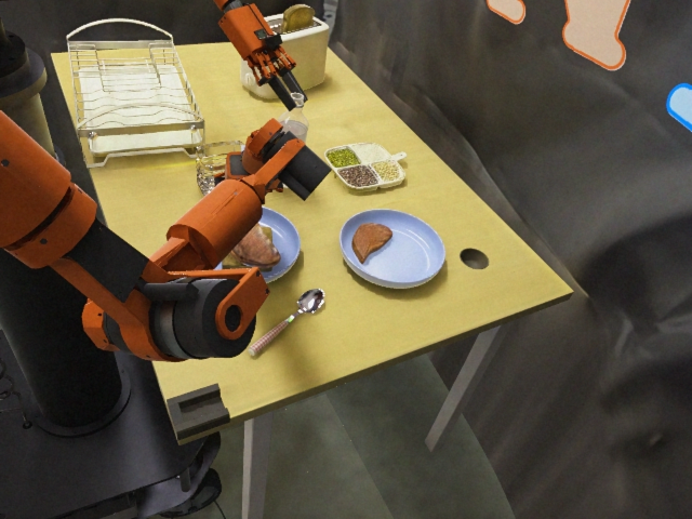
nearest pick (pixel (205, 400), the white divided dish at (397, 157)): Pixel (205, 400)
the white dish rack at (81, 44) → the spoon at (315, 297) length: 93.6 cm
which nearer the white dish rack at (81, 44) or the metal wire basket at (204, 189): The metal wire basket
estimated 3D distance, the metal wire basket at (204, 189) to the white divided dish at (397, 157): 47.4 cm
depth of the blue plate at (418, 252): 110.6 cm
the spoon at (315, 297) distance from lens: 97.2 cm
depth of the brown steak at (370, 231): 109.9 cm
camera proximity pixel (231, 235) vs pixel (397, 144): Pixel (231, 235)
